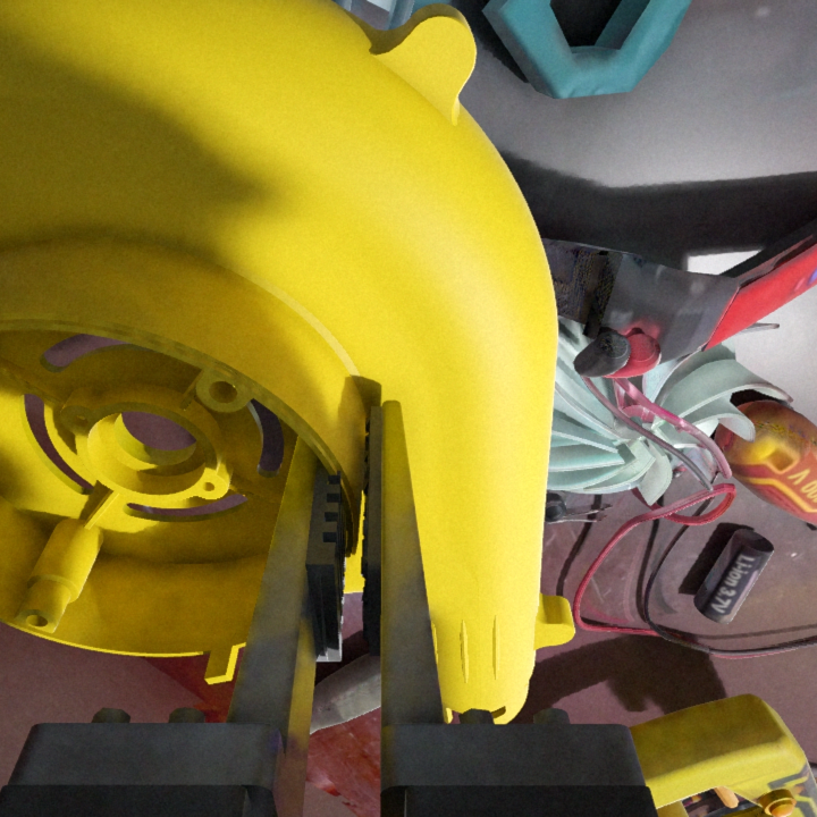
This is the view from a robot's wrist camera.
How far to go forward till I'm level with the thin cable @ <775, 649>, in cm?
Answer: The thin cable @ <775, 649>: 10.3 centimetres.
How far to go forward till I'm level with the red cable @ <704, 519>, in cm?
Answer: The red cable @ <704, 519>: 8.6 centimetres.
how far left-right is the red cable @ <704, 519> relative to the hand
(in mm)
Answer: Best guess: 133 millimetres right.
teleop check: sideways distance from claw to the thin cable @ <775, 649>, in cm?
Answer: My estimate is 21.2 centimetres right.
